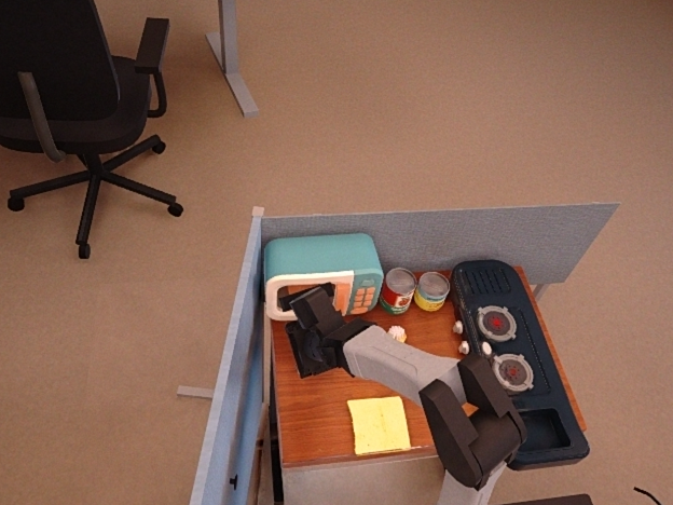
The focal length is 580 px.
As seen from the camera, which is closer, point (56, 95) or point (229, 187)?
point (56, 95)

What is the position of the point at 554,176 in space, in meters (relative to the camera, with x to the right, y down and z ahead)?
(0.987, -0.344, 2.636)

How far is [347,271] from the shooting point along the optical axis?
1121 millimetres

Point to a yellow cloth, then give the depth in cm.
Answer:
(371,428), 108.3 cm

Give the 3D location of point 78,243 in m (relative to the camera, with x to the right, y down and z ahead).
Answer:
(-0.915, -0.033, 2.067)

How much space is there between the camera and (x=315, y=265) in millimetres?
1121

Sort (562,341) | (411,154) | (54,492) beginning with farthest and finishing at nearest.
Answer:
(411,154) → (562,341) → (54,492)

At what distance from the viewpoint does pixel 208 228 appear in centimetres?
225.9

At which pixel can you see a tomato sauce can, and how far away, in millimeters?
(392,298), 1209 millimeters

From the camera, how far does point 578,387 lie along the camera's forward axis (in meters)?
1.996

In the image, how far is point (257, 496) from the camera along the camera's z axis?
5.510 ft

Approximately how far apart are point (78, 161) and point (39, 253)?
478mm

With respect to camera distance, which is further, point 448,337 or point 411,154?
point 411,154

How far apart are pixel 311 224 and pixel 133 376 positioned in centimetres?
103.2

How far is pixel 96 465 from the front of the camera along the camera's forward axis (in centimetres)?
168.8

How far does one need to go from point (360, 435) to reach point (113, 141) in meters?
1.267

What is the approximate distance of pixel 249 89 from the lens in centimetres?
280.0

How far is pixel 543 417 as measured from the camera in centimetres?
112.6

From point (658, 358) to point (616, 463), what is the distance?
1.537 ft
